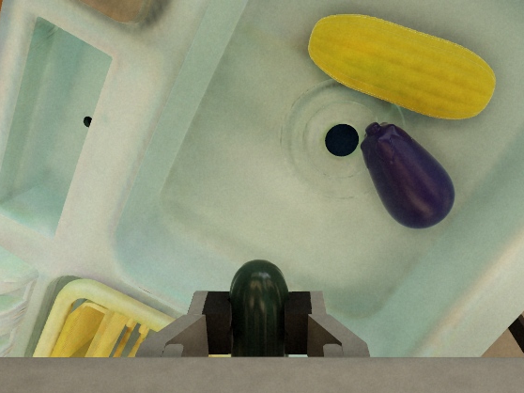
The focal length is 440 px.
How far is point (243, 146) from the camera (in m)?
0.247
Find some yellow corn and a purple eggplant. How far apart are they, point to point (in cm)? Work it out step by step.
Yellow corn: pixel (414, 59), depth ≈ 19.1 cm
Purple eggplant: pixel (408, 198), depth ≈ 21.3 cm
Difference across the image ≈ 5.9 cm
Depth difference = 21.3 - 19.1 = 2.2 cm
Total distance = √(difference across the image² + depth difference²) = √(5.9² + 2.2²) = 6.3 cm
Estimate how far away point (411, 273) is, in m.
0.265
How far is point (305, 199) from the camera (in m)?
0.256
